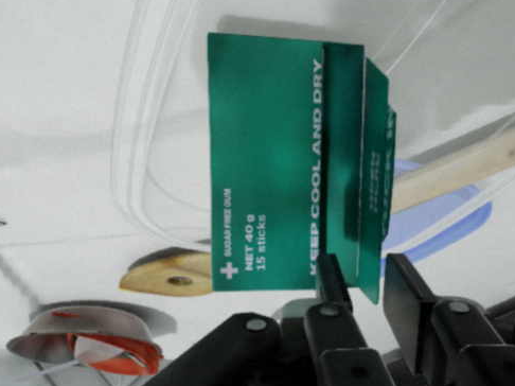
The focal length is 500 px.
### Does the wooden spatula near x=194, y=263 lie closer than 40 centimeters to the tips of the claw?
Yes

### Does reaching the frosted measuring scoop near x=86, y=347 mean moving the hand left or right?
Left

### Looking at the image, does the green packet near x=302, y=120 sit to the right of the end effector?
No

### How far sideways must you move the gripper to be aligned with the point at x=83, y=209 in centimeters? A rough figure will do.
Left 14 centimeters

### Do you know how far the fingertips are from the point at x=358, y=225 in centimeters? A rough figure will do.
Around 3 centimeters

### From the tips of the fingers, how far forward along the approach axis is the point at x=83, y=209 in centimeters? A rough figure will do.
Around 13 centimeters

